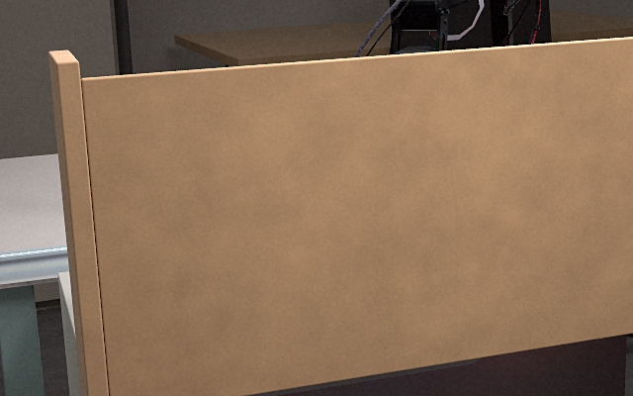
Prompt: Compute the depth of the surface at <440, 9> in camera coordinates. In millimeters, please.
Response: 947 mm.

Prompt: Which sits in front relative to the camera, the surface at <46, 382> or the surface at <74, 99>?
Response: The surface at <74, 99>.

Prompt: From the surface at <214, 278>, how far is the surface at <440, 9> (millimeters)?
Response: 310 mm.

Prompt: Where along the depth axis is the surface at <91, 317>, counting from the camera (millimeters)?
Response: 820 mm.

